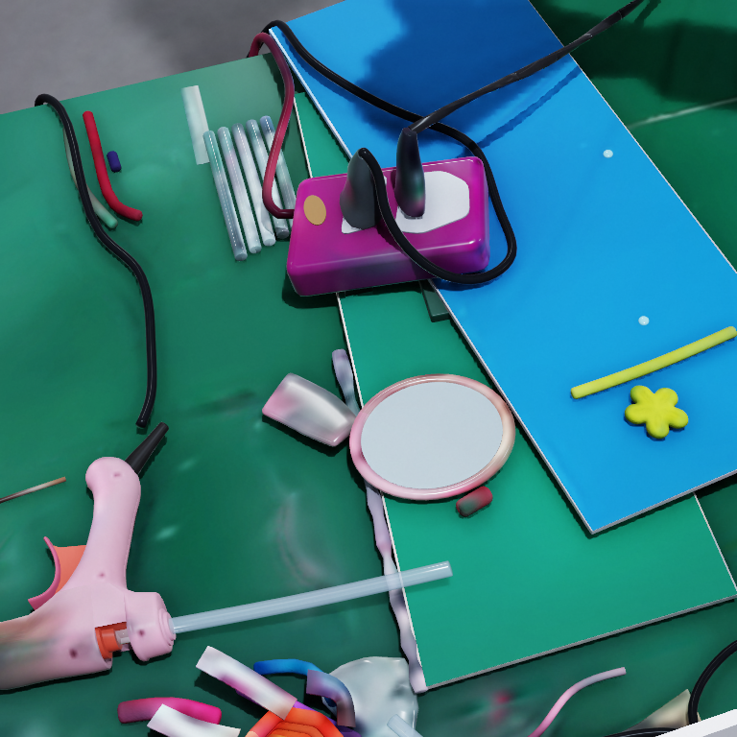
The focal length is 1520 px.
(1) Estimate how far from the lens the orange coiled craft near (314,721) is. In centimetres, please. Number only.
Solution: 70.9
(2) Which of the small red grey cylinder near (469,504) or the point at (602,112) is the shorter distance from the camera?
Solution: small red grey cylinder near (469,504)
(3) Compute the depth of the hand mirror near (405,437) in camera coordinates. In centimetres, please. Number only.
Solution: 79.3
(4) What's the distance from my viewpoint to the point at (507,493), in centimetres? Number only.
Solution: 78.4
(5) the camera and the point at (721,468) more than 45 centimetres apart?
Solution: Yes.
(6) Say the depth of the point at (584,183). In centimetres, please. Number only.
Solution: 87.7
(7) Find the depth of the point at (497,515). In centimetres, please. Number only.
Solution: 77.7
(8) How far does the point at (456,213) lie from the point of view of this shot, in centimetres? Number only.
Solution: 83.0
